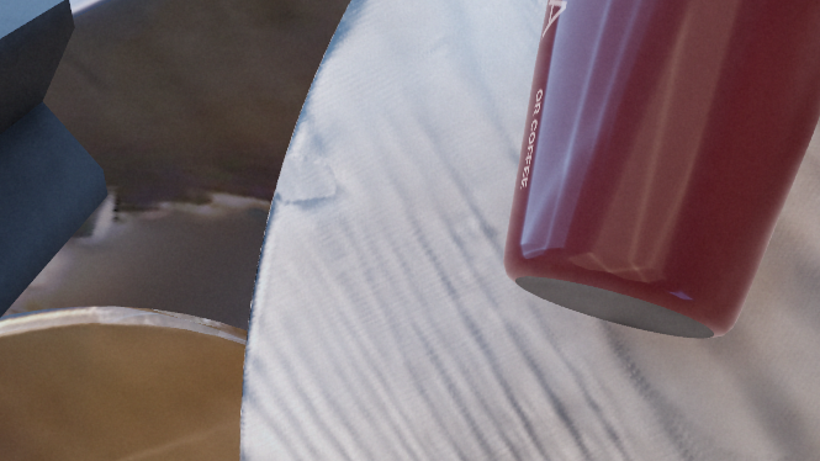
Input: I'm aiming for the spot at pixel (719, 67): left or right from here?
Output: right
Input: How far forward must the end effector still travel before its fingertips draw even with the spot at pixel (715, 201) (inches)? Number only.
Output: 4.6
Input: which way to nudge the arm for the spot at pixel (715, 201), left or right
Output: right
Input: Is the spot at pixel (719, 67) beyond where the jaws end up after a 10 inches advance along their pointing direction?
Output: No
